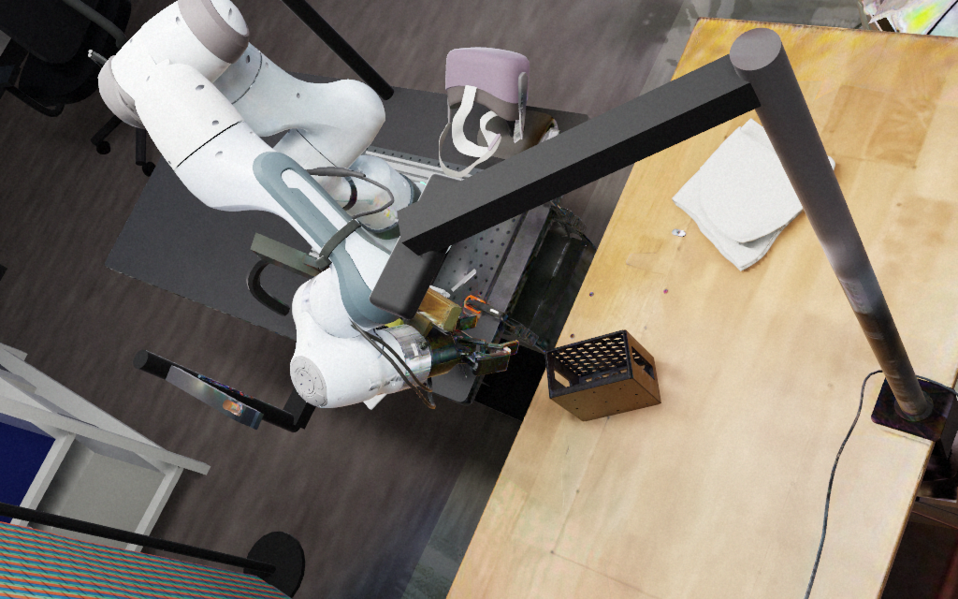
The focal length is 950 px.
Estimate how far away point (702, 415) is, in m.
1.449
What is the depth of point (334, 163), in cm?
151.1
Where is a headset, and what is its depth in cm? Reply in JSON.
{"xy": [486, 87], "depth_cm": 170.0}
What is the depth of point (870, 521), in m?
1.282
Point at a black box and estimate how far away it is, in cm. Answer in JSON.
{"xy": [623, 386], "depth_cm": 140.7}
